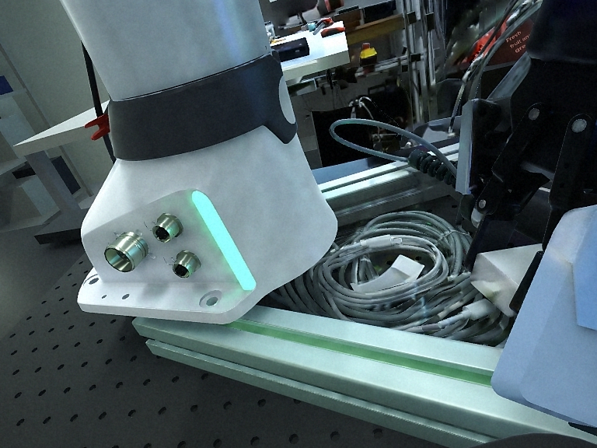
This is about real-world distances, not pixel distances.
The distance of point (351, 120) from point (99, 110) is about 239 mm.
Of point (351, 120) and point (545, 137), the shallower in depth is point (545, 137).
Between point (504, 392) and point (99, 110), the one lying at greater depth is point (99, 110).
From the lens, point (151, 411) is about 263 mm away.
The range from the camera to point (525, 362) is 128 mm.
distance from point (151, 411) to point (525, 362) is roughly 244 mm
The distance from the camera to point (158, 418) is 256 mm.
